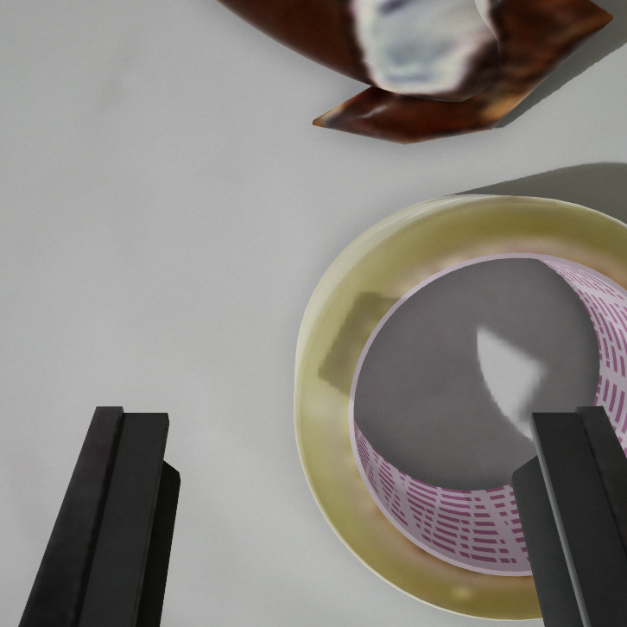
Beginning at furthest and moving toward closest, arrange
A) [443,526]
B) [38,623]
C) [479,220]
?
[443,526] → [479,220] → [38,623]

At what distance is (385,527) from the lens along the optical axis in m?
0.186

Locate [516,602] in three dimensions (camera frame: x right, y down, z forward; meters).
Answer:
(0.050, 0.071, 0.188)

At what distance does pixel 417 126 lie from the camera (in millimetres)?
208

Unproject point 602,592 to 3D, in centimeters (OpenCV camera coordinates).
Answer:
(3.9, 3.7, 10.3)

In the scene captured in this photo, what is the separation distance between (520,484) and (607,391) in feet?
0.339

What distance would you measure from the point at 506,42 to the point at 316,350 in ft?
0.290

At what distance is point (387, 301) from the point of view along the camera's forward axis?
18.0 centimetres

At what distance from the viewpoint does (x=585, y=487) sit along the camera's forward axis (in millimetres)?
115

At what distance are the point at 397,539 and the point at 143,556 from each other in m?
0.094

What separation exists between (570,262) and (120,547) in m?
0.121

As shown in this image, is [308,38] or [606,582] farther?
[308,38]

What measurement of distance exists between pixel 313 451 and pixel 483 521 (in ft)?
0.204

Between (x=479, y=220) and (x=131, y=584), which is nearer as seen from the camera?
(x=131, y=584)

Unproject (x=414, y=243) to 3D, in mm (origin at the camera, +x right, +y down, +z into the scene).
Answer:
(23, -16, 178)

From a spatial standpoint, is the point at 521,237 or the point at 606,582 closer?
the point at 606,582

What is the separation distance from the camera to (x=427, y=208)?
19.4 centimetres

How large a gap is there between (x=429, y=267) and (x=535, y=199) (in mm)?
29

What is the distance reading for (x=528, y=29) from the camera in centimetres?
18.5

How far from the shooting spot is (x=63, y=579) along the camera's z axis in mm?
103

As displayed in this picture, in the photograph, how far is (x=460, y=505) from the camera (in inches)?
8.85

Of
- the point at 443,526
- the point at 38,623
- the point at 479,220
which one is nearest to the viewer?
the point at 38,623

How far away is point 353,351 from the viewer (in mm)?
181
